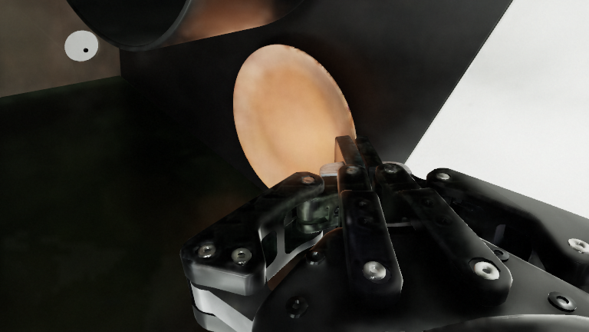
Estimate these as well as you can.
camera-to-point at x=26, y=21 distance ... 9.3 inches
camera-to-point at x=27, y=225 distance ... 7.2 inches
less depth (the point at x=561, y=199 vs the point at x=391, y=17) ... the point at x=391, y=17
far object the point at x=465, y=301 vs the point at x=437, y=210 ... the point at x=437, y=210
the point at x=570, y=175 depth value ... 7.8 inches
